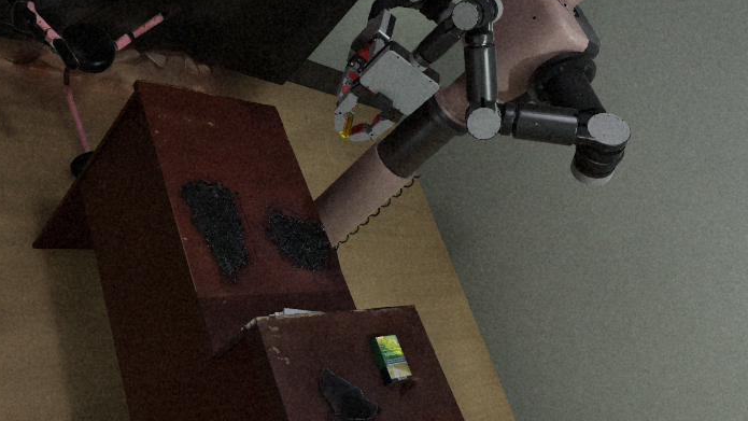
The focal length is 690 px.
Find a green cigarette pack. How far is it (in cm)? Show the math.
Position in the image: (383, 354)
Opposite edges: (382, 337), (399, 383)
Span in pixels = √((399 - 382)² + (383 - 337)²) = 49 px
True span ≈ 9.7 cm
Distance from the camera = focal length · true span / span in pixels = 690 · 9.7 / 49 = 136.6 cm
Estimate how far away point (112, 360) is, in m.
2.088
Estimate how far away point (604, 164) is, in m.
1.507
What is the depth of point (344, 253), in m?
3.056
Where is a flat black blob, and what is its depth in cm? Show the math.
Position in the image: (341, 398)
Opposite edges: (318, 383), (372, 417)
Span in pixels = √((372 - 318)² + (417 - 383)²) = 64 px
True span ≈ 12.6 cm
Distance from the camera = focal length · true span / span in pixels = 690 · 12.6 / 64 = 135.8 cm
